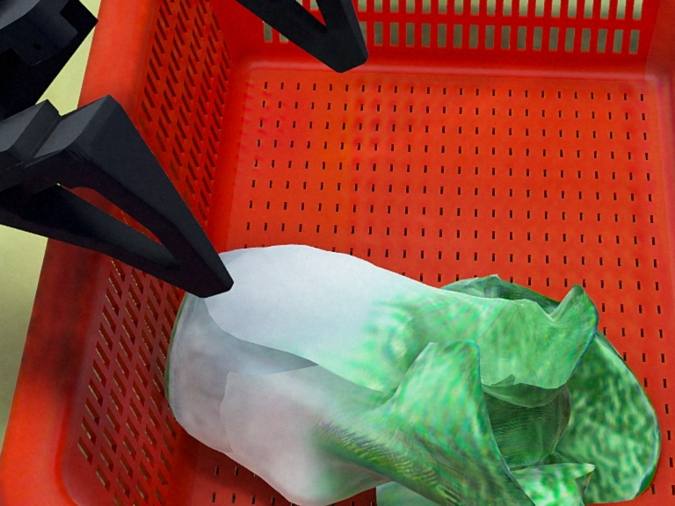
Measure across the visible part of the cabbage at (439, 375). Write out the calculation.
Actual size ≈ 17.2 cm
Opposite edges: (164, 375), (635, 375)
Apparent size = 635 - 164 = 471 px
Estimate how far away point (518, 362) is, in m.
0.532
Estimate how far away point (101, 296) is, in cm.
52.7
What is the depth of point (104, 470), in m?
0.514
